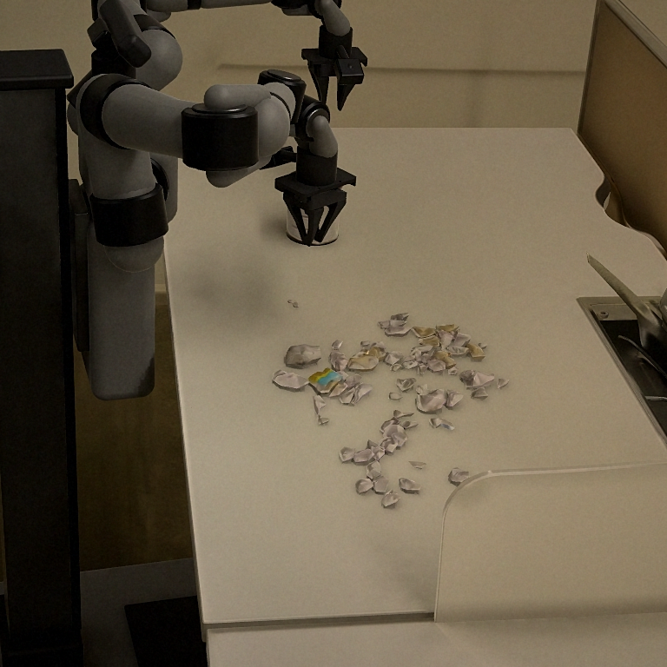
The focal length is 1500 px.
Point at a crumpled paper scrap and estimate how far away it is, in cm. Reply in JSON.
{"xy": [427, 405], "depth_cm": 197.9}
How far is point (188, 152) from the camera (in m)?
1.702
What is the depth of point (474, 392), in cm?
202.7
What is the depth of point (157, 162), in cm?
199.8
